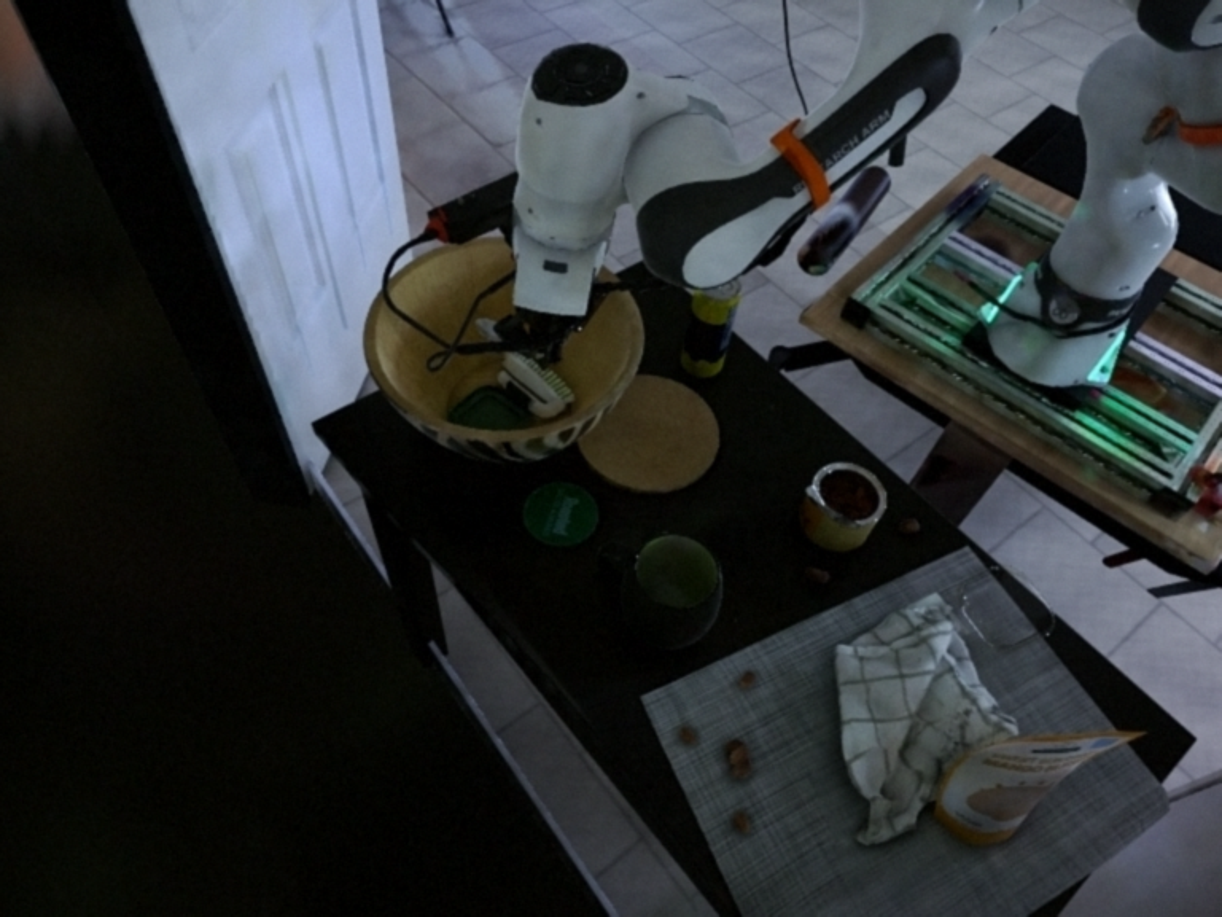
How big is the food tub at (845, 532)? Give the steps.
Physical size ≈ 10.4 cm
Edge pixels: (815, 544), (865, 469)
Size in the image = √((865 - 815)² + (544 - 469)²) = 90 px
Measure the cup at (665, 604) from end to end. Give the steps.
Physical size ≈ 11.6 cm
Edge pixels: (653, 536), (673, 649)
Size in the image = √((673 - 653)² + (649 - 536)²) = 115 px
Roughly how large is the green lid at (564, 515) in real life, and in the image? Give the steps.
Physical size ≈ 8.8 cm
Edge pixels: (521, 515), (597, 515)
Size in the image = 597 - 521 = 76 px
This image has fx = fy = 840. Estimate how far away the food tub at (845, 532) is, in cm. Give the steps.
Depth = focal length · physical size / size in the image = 840 · 10.4 / 90 = 97.1 cm
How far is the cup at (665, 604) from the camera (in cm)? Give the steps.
Depth = focal length · physical size / size in the image = 840 · 11.6 / 115 = 84.7 cm
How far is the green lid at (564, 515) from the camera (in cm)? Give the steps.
Depth = focal length · physical size / size in the image = 840 · 8.8 / 76 = 97.3 cm
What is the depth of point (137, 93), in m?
1.035
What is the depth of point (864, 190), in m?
1.398
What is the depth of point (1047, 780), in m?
0.740
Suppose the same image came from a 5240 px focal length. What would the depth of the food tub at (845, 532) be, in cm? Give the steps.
Depth = focal length · physical size / size in the image = 5240 · 10.4 / 90 = 605.5 cm
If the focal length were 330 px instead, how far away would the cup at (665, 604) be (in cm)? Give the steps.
Depth = focal length · physical size / size in the image = 330 · 11.6 / 115 = 33.3 cm
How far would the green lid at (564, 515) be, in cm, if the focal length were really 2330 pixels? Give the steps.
Depth = focal length · physical size / size in the image = 2330 · 8.8 / 76 = 269.8 cm
